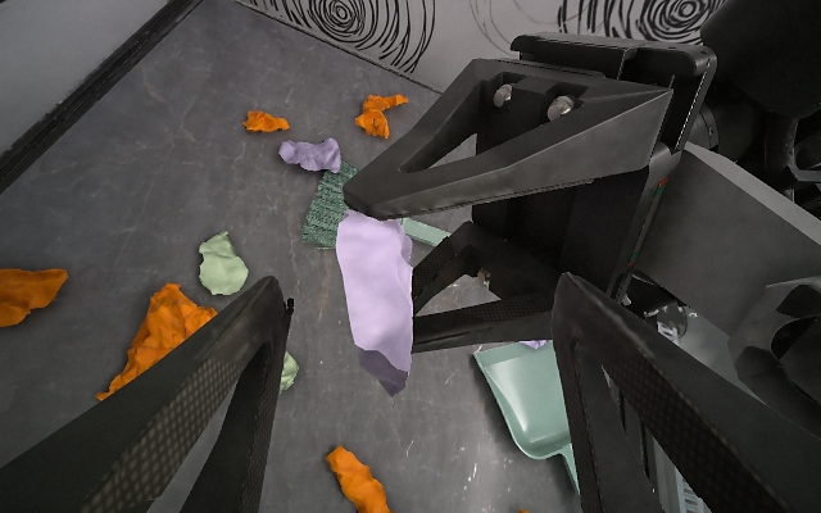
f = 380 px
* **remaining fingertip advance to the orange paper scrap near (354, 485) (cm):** 5
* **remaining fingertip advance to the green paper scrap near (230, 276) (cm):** 21
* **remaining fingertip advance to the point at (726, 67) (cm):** 9
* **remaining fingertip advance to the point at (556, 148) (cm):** 2
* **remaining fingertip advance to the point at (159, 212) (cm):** 27
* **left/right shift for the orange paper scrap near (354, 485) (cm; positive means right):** -5
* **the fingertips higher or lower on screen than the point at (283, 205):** lower
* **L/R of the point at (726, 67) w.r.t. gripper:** right
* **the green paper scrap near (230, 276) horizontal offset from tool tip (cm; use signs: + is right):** -19
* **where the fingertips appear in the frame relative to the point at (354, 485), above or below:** above
